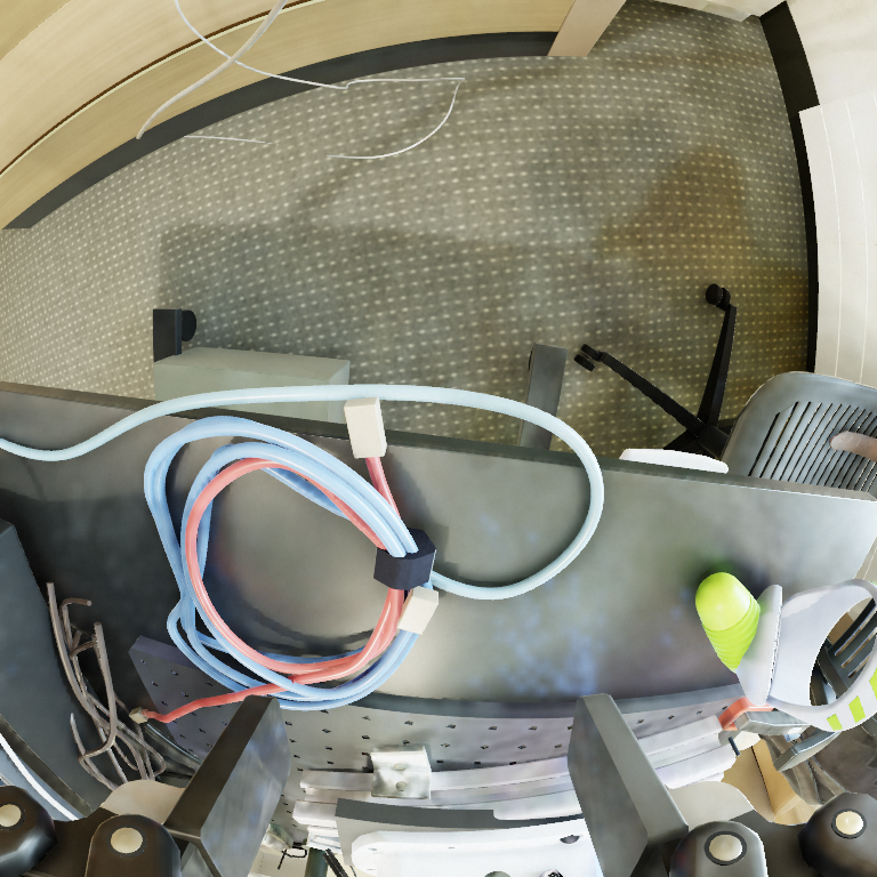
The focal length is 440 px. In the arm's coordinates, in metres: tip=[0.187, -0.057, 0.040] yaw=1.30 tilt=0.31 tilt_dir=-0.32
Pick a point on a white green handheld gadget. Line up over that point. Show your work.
White green handheld gadget: pixel (765, 642)
Spot straight below the gripper: (437, 490)
Error right in the image ≈ 0.165 m
Error up in the image ≈ -0.070 m
Image right, in the arm's axes = (cos(yaw), sin(yaw)) = (cos(1.30), sin(1.30)) = (0.267, 0.964)
Image up, in the arm's axes = (-sin(yaw), cos(yaw)) = (-0.964, 0.267)
Move = error right * image right + error up * image up = 0.165 * (0.267, 0.964) + (-0.070) * (-0.964, 0.267) = (0.112, 0.140) m
New position = tip + move = (0.187, -0.057) + (0.112, 0.140) = (0.299, 0.083) m
Length of the move = sqrt(0.112^2 + 0.140^2) = 0.179 m
Lined up to begin with (within 0.02 m)? 0.179 >= 0.02, so no
